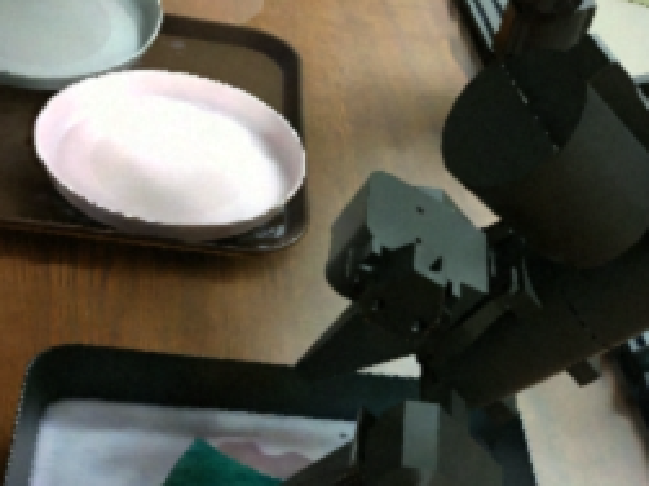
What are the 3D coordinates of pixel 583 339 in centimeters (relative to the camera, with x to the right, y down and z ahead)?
(10.1, 3.8, 45.3)

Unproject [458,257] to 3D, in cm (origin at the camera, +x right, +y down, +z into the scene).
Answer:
(5.3, 0.6, 46.1)

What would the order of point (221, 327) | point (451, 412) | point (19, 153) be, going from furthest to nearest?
1. point (19, 153)
2. point (221, 327)
3. point (451, 412)

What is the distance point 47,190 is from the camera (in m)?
0.786

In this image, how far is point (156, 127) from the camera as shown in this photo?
2.823 ft

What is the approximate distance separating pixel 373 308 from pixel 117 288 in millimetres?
329

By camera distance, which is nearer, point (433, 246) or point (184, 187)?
point (433, 246)

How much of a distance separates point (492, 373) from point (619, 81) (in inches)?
5.41

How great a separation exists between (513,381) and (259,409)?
216mm

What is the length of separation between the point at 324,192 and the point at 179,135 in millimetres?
113

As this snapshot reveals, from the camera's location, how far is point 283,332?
2.381ft

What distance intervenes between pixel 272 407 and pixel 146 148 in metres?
0.263

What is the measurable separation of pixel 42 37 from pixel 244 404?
402 millimetres

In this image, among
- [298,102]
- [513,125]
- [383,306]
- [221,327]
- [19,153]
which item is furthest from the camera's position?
[298,102]

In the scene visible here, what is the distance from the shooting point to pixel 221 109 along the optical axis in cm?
89.0

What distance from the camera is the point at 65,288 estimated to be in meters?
0.720

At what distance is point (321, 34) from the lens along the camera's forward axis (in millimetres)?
1035

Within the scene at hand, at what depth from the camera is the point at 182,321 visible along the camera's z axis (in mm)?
716

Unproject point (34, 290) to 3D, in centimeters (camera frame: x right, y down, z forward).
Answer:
(-17.4, 2.9, 71.3)

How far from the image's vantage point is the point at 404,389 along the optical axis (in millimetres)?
653

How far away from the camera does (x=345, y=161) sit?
887 mm

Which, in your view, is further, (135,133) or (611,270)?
(135,133)

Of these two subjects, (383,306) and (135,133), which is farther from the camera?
(135,133)
